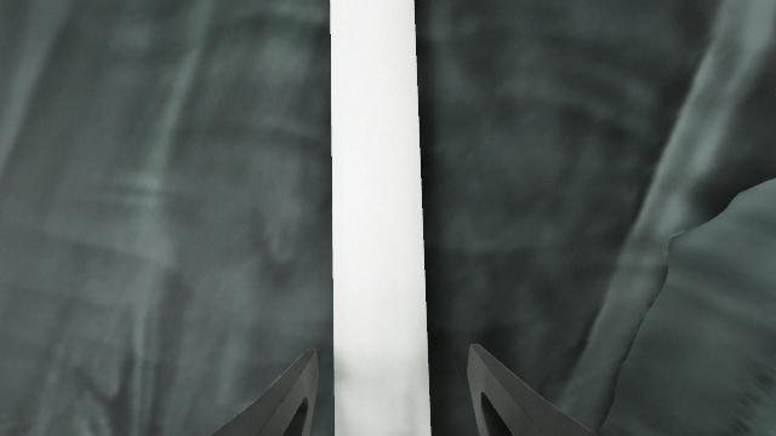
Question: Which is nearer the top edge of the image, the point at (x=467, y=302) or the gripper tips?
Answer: The point at (x=467, y=302) is nearer the top of the image than the gripper tips.

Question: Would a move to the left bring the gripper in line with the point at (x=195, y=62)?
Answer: Yes

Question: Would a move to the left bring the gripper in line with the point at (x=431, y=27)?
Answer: No

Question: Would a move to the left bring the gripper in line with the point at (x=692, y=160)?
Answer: No

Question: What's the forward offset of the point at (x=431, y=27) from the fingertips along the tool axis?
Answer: About 5.8 centimetres along the axis.

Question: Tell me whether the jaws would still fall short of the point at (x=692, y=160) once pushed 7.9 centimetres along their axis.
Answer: No

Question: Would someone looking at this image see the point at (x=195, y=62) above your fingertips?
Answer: Yes.

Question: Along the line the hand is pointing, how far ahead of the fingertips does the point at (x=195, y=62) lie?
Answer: 5.1 centimetres forward.

